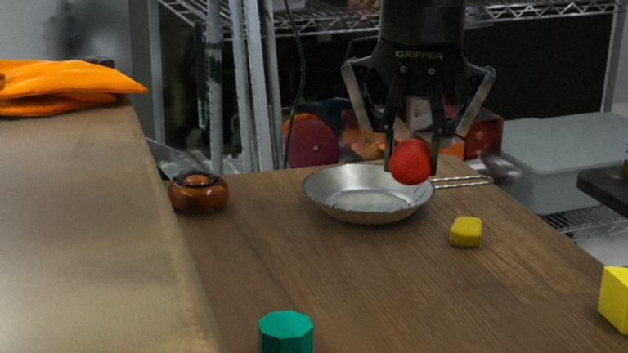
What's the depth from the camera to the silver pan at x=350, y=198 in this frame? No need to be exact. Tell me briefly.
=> Roughly 93 centimeters.
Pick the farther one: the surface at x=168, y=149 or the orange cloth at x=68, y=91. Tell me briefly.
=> The surface at x=168, y=149, it's more distant.
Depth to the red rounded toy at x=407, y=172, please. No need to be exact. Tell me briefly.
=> Around 79 centimeters.
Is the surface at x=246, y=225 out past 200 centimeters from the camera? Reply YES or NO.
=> NO
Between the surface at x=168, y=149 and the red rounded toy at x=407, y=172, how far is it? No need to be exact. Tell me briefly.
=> It comes to 157 centimeters.
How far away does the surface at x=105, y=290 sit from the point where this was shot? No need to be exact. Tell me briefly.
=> 47 centimeters.
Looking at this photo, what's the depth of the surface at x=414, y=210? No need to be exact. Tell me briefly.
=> I'd estimate 87 centimeters.
